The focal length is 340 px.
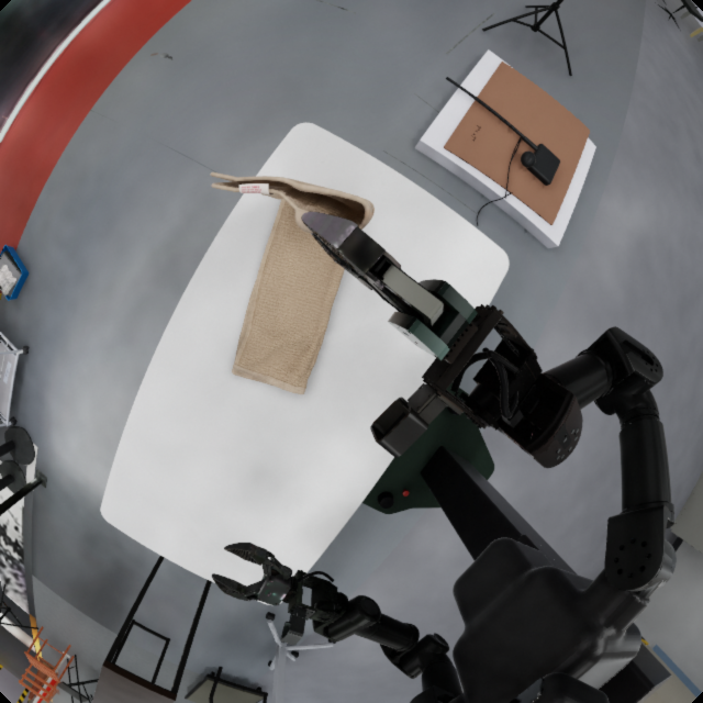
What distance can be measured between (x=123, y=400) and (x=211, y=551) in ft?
3.551

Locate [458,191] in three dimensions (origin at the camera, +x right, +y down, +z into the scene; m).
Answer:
(0.519, -0.775, 1.454)

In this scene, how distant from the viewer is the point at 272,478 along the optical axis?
0.736 meters

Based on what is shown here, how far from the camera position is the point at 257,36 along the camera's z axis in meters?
1.221

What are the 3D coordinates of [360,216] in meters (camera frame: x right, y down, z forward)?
(0.009, -0.135, 0.321)

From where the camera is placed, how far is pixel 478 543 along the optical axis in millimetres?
782

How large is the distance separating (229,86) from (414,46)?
103.4 cm

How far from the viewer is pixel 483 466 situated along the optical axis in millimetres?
1316

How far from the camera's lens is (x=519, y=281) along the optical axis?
60.85 inches

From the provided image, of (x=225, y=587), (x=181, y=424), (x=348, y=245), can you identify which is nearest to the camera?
(x=348, y=245)

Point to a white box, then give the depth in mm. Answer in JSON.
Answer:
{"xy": [534, 225], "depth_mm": 1425}

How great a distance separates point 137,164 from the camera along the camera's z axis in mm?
1277

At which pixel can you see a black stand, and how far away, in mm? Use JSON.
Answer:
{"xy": [543, 156], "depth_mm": 1311}

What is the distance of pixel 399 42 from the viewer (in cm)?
129.8

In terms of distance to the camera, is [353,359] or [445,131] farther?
[445,131]

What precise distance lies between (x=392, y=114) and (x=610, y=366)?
153.7cm

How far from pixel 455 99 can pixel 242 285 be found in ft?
4.831

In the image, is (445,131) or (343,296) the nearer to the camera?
(343,296)

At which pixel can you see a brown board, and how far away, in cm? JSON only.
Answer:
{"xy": [567, 143], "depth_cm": 136.0}

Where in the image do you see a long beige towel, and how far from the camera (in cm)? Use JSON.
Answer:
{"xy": [265, 349], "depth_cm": 67.2}

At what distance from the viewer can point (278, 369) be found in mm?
686
